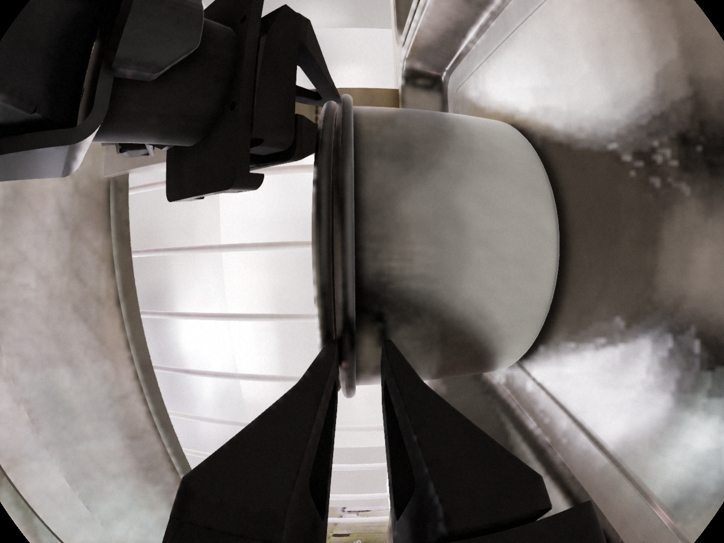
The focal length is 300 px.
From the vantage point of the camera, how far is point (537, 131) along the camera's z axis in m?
0.113

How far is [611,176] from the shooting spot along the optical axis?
72 mm

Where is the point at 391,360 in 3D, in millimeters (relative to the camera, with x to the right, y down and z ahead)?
(9, 27, 86)

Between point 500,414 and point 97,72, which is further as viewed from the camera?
point 500,414

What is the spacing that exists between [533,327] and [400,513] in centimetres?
9.4

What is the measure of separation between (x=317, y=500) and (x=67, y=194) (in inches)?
15.50

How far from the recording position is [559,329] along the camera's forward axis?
0.107 metres

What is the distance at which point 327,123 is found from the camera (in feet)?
0.352

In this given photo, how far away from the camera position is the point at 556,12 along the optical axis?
73 millimetres

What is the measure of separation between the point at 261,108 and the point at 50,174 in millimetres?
88

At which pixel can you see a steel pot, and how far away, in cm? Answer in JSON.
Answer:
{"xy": [460, 304], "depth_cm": 10.6}

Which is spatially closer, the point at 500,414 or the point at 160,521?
the point at 500,414

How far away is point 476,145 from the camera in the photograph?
110 millimetres

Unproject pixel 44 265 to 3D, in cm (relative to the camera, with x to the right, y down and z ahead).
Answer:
(-34.2, -0.6, 18.6)

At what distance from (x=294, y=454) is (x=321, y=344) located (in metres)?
0.063

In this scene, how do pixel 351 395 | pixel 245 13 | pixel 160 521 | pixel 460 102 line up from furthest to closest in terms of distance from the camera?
pixel 160 521 > pixel 460 102 > pixel 351 395 > pixel 245 13

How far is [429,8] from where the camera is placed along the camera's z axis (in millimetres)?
143

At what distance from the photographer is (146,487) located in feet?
0.955
